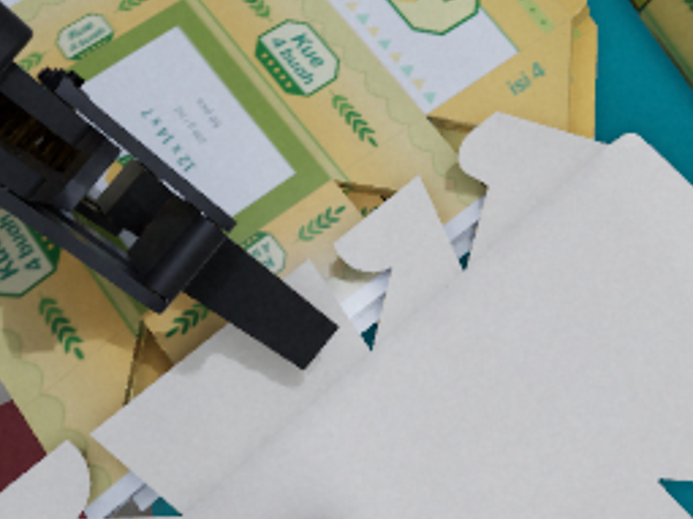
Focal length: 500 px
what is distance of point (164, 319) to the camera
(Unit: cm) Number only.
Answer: 24.5
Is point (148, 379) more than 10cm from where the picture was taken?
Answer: Yes.
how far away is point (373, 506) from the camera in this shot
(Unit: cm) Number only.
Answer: 24.1
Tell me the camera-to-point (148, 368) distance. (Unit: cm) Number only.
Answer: 24.6
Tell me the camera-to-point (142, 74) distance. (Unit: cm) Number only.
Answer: 28.0
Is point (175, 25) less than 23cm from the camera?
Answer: No.
